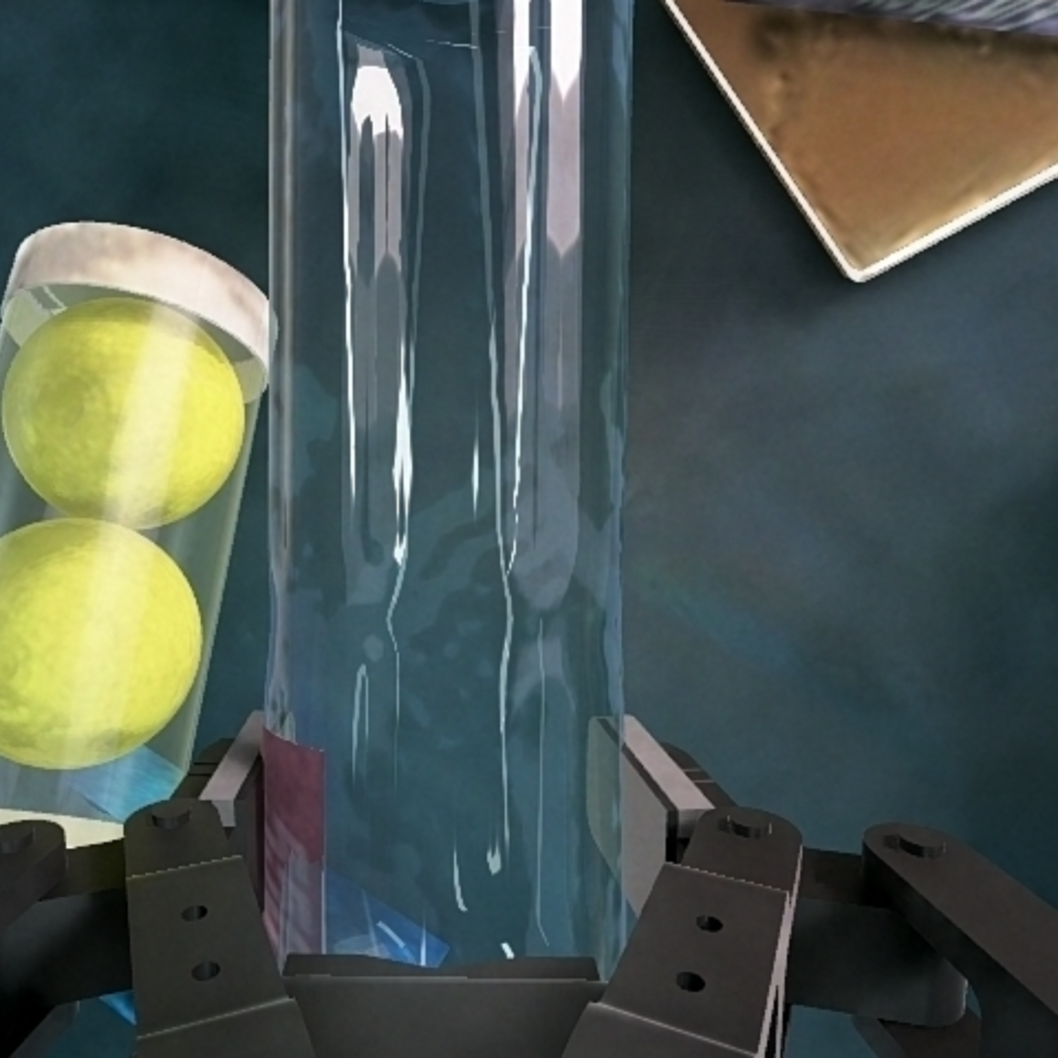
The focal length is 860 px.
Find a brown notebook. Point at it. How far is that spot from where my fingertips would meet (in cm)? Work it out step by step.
Where the fingertips would meet: pixel (443, 769), depth ≈ 15.2 cm
Brown notebook: pixel (937, 133), depth ≈ 21.3 cm
Forward = object depth - fingertip depth = 21.3 - 15.2 = 6.1 cm
Right of the fingertips ≈ 12.5 cm
Down from the fingertips ≈ -14.1 cm
Total distance = √(forward² + right² + down²) = √(6.1² + 12.5² + (-14.1)²) = 19.8 cm
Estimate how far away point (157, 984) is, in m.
0.07
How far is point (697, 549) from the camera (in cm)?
23.9
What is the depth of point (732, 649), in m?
0.24
